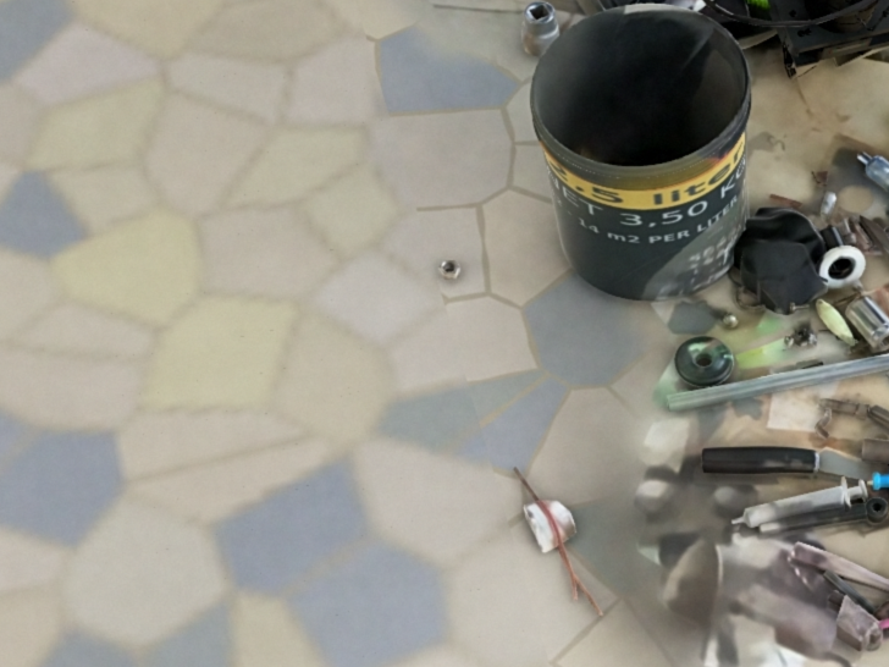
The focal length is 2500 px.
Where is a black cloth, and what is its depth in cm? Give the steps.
Pixel: (791, 249)
Edges: (741, 281), (820, 234)
Apparent size = sqrt((820 - 741)**2 + (281 - 234)**2) = 92 px
True size ~ 7.3 cm
Depth = focal length * true size / apparent size = 2500 * 7.3 / 92 = 198.4 cm
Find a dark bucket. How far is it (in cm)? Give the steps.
Pixel: (674, 170)
Edges: (640, 3), (640, 300)
Apparent size = 300 - 3 = 297 px
True size ~ 23.3 cm
Depth = focal length * true size / apparent size = 2500 * 23.3 / 297 = 196.1 cm
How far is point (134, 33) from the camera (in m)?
2.210
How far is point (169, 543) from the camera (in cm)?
187.3
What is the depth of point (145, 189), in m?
2.093
